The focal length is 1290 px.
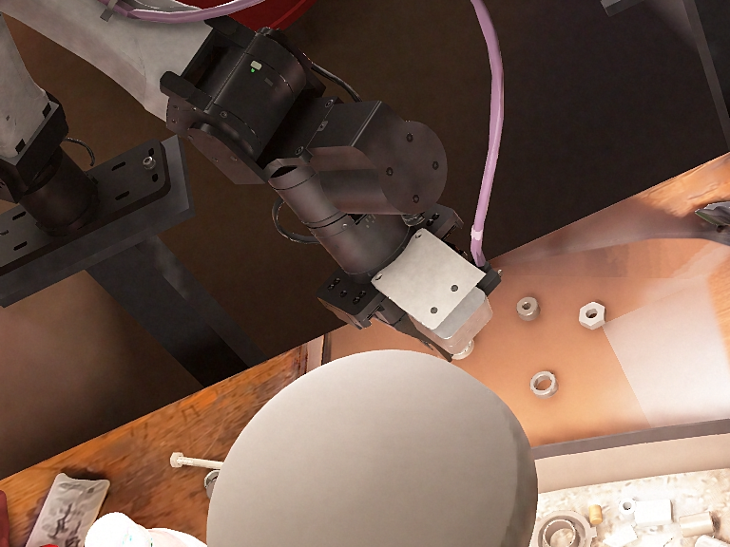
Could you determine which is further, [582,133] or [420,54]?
[420,54]

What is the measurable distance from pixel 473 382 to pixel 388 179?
0.905ft

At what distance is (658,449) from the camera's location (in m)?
0.829

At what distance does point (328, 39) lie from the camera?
248.5cm

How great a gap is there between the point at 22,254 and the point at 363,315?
45.7cm

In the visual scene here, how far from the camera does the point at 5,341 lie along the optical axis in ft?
7.796

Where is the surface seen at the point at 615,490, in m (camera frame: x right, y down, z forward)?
(0.167, 0.145, 0.860)

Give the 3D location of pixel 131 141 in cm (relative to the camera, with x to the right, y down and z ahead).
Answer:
(-46.2, -26.1, 255.5)

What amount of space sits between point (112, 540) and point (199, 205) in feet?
5.517

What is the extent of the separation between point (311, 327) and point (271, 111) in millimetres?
1304

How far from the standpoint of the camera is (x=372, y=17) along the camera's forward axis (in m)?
2.468

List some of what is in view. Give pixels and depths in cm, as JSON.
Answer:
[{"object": "nut", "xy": [590, 324], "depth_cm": 93.8}, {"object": "metal spacer", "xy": [548, 376], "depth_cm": 92.6}, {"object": "long bolt", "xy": [179, 457], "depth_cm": 101.9}, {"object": "beige short cylinder", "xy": [703, 519], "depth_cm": 80.9}]

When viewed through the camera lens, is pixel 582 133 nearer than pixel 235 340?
No

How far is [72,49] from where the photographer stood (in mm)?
824

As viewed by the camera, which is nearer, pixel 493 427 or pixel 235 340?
pixel 493 427

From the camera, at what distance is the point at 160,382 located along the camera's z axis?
216.0cm

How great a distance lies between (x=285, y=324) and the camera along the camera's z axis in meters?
2.119

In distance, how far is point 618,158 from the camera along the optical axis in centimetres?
203.0
